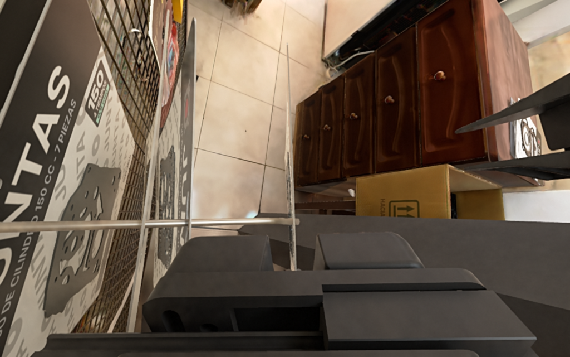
What distance along the pointing axis separates the jaws from the grey wire rack at column 127, row 9? [cm] A rough figure will do. Say it as you would aloud.
twenty-two centimetres
What's the planar correction from the current tool axis to the grey wire rack at column 127, row 9? [cm] A rough figure will do. Say it as you would aloud.
left twenty centimetres, then up nineteen centimetres
